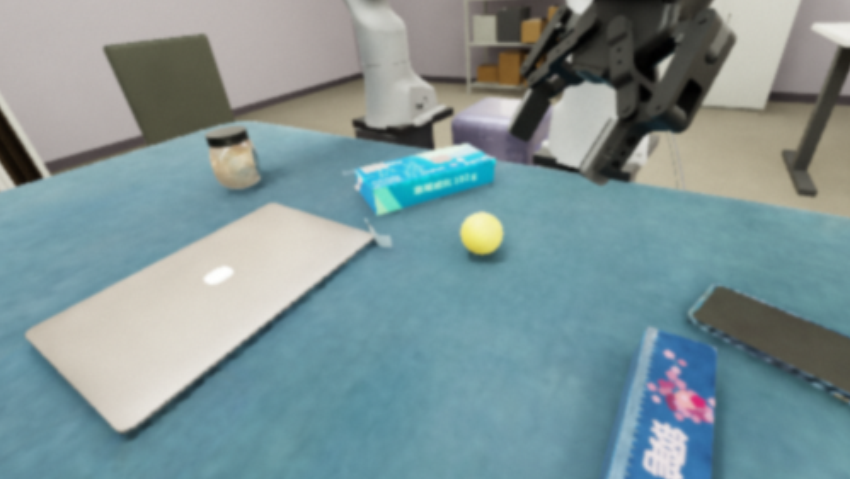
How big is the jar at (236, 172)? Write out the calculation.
Actual span ~ 7.3 cm
Edge pixels: (232, 146), (239, 188)
Span in pixels = sqrt((239 - 232)**2 + (188 - 146)**2) = 43 px
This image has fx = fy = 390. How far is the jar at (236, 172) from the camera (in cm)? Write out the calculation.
Distance = focal length * actual span / span in pixels = 390 * 7.3 / 43 = 66.2 cm
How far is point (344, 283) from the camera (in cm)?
44.8
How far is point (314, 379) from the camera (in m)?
0.338
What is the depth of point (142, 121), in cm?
141.4
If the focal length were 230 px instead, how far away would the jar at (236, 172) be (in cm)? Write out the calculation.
Distance = focal length * actual span / span in pixels = 230 * 7.3 / 43 = 39.0 cm
